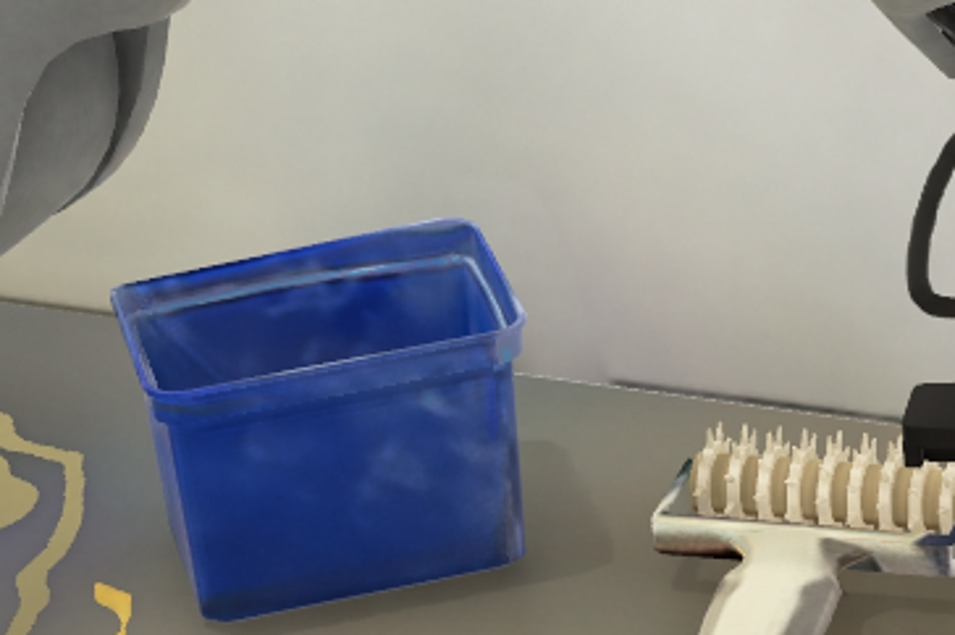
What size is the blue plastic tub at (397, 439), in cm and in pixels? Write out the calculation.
Physical size ≈ 13.5 cm
Edges: (158, 458), (513, 383)
Apparent size = sqrt((513 - 158)^2 + (458 - 383)^2) = 363 px
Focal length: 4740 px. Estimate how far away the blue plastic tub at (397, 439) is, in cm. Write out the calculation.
Distance = focal length * physical size / apparent size = 4740 * 13.5 / 363 = 176.3 cm
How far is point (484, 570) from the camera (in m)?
1.800
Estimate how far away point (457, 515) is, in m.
1.783
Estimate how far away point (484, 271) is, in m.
1.819
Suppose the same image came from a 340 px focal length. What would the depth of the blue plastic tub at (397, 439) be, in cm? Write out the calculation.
Distance = focal length * physical size / apparent size = 340 * 13.5 / 363 = 12.6 cm
